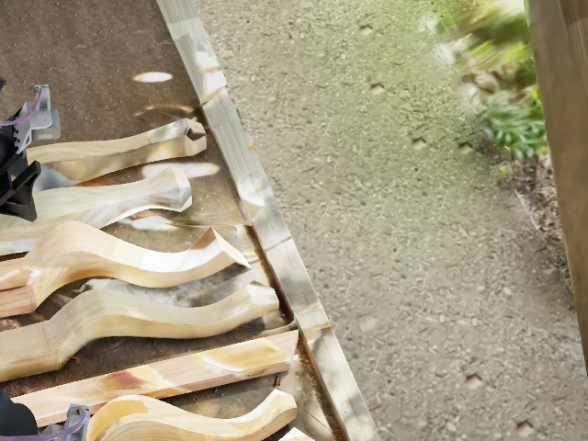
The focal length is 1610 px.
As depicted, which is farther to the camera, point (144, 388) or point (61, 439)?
point (144, 388)

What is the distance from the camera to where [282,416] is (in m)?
2.197

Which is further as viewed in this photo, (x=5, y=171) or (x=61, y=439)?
(x=5, y=171)

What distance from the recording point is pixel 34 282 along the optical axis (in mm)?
2320

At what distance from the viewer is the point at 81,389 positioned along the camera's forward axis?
7.317 feet

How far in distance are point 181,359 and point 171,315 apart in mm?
72

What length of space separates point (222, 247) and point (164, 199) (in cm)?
15.1

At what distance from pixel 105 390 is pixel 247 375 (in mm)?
201

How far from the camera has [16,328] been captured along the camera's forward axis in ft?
7.458

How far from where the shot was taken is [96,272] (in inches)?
93.17

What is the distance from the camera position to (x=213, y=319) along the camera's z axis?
2.316 meters

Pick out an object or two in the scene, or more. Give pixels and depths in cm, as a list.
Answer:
- curved wooden leg [175,143]: 257.6 cm
- large leg blank [28,275]: 232.8 cm

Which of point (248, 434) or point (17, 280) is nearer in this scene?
point (248, 434)

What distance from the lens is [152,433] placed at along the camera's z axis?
2162 millimetres

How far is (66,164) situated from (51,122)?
207 mm

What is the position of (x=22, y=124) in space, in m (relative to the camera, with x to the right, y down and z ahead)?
(-0.388, -0.137, 2.297)

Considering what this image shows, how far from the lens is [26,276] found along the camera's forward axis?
2.328m

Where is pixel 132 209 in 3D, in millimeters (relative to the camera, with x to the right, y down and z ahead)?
(-249, -18, 2486)
